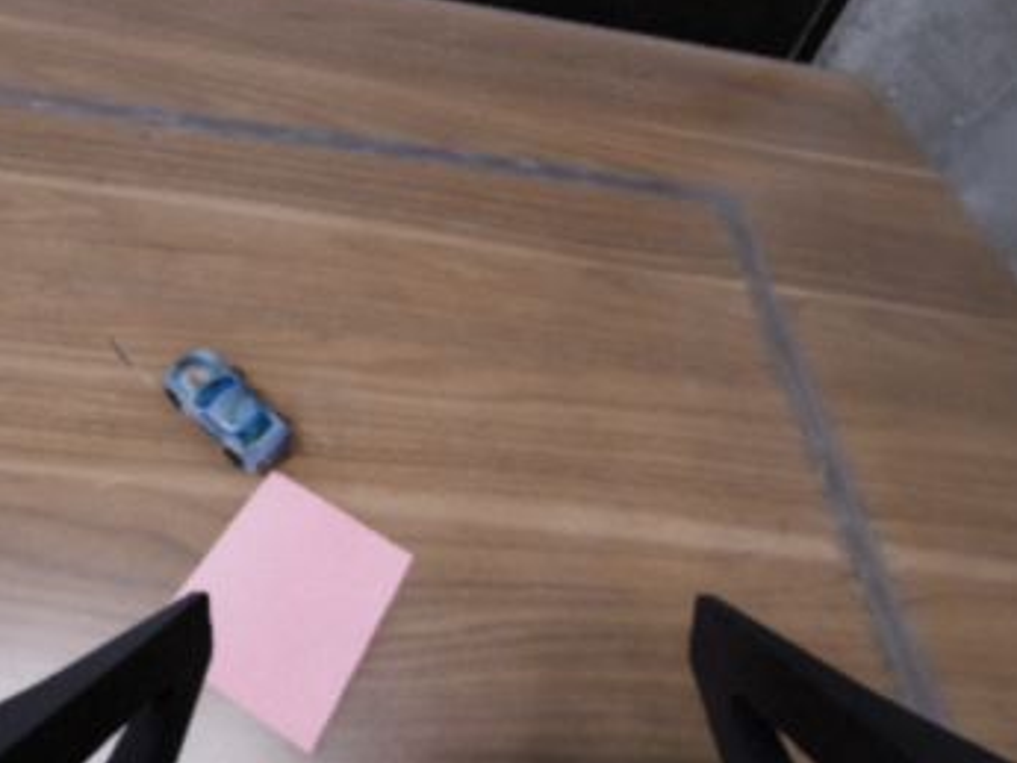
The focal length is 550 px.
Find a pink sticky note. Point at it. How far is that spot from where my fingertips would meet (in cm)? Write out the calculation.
Where the fingertips would meet: at (448, 623), depth ≈ 10.2 cm
Pink sticky note: at (293, 628), depth ≈ 22.0 cm
Forward = object depth - fingertip depth = 22.0 - 10.2 = 11.8 cm
Right of the fingertips ≈ -6.1 cm
Down from the fingertips ≈ 7.0 cm
Distance = √(forward² + right² + down²) = √(11.8² + (-6.1)² + 7.0²) = 15.0 cm
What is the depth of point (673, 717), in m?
0.221
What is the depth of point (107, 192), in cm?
34.5
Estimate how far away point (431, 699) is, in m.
0.213
